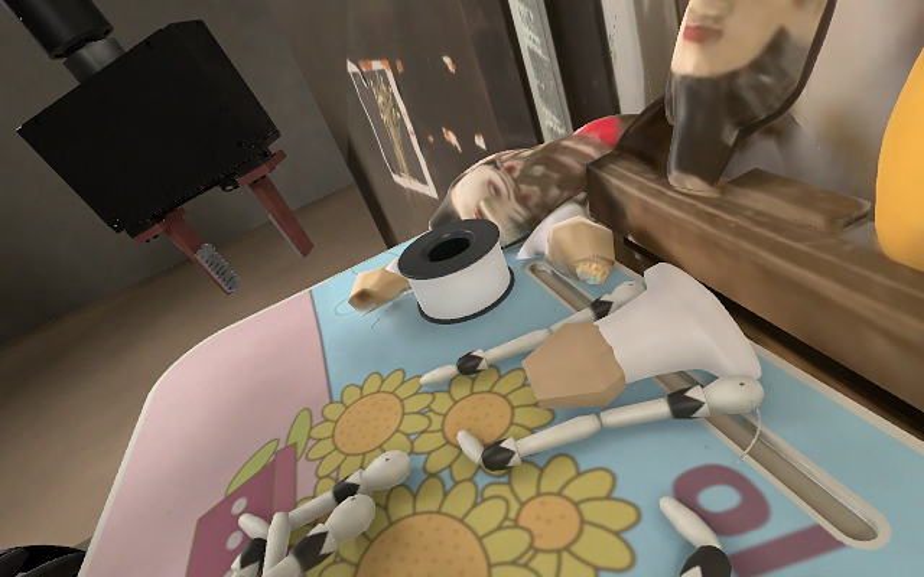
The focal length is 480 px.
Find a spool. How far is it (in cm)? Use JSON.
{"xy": [461, 274], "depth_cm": 35.6}
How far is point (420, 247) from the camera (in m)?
0.40
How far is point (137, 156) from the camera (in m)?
0.33
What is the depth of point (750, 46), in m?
0.26
